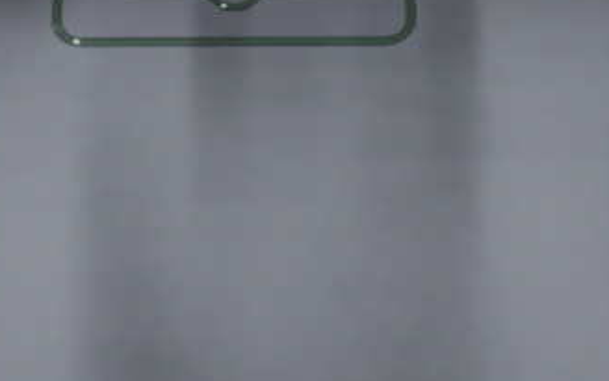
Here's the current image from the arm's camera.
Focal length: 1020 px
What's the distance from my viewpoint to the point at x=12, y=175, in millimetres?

145 millimetres.

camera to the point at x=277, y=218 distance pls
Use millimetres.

144 millimetres.

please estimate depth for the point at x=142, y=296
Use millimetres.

141 millimetres.

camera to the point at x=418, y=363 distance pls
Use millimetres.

140 millimetres.

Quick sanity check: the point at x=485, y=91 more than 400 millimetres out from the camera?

No.

